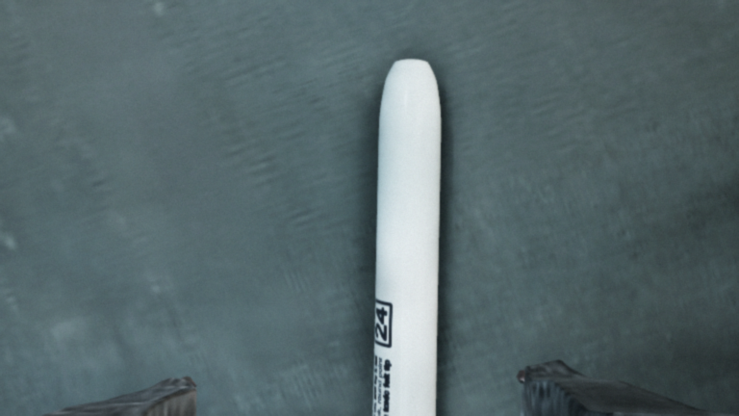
Q: Please report the distance between the lens and the surface at [0, 279]. Give it in cm.
A: 13.8 centimeters
Q: How far is the white pen @ [396, 343] from me, looking through this camera? Give it in cm.
A: 12.7 centimeters
Q: What's the range from the camera to the surface at [658, 195]? Give it in cm.
A: 13.6 centimeters
Q: how about the surface at [157, 49], is it farther than 6 centimeters from the camera
Yes or no?
A: yes
Q: depth of the surface at [459, 204]
Give it in cm.
A: 13.6 centimeters
Q: What is the depth value of the surface at [178, 134]? Give it in cm.
A: 13.6 centimeters
